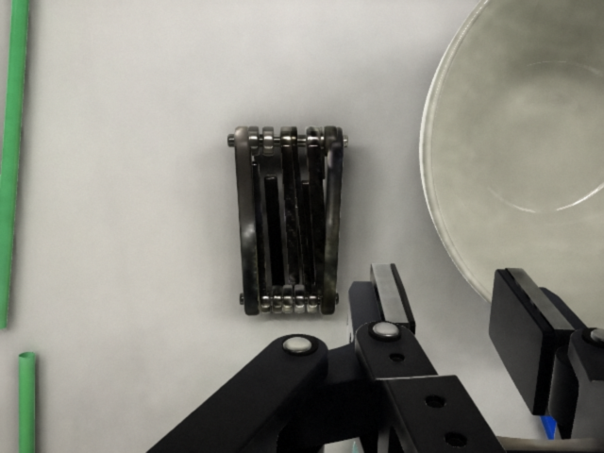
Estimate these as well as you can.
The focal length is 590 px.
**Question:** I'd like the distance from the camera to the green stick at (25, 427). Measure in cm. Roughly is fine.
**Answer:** 30cm

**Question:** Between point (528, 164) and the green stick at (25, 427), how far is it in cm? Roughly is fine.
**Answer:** 28cm

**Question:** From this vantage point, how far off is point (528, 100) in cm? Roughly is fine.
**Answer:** 28cm

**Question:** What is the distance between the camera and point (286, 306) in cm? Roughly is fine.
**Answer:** 28cm

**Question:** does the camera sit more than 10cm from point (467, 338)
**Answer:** yes

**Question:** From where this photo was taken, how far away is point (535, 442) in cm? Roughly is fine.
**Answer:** 9cm

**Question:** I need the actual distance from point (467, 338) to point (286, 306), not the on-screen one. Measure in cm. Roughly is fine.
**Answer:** 10cm

